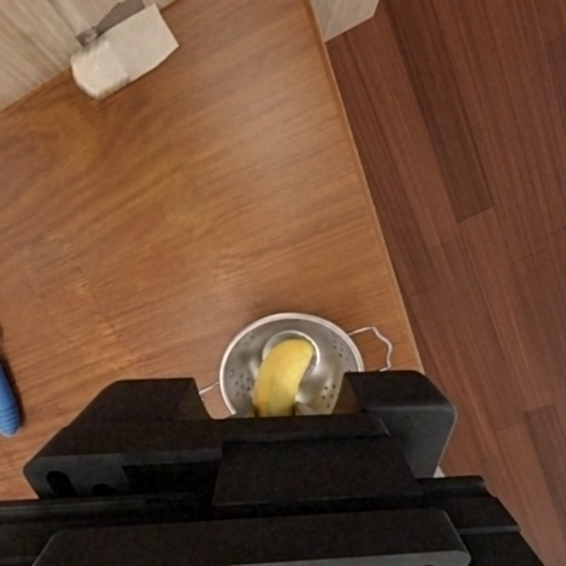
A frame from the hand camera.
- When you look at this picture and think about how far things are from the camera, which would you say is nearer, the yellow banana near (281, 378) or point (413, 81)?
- The yellow banana near (281, 378) sits closer.
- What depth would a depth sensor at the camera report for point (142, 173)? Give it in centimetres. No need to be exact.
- Close to 15 centimetres.
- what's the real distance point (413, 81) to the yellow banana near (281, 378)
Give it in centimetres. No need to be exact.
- About 94 centimetres, straight-line.
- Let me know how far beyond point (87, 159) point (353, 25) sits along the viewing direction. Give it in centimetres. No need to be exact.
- 5 centimetres more distance.
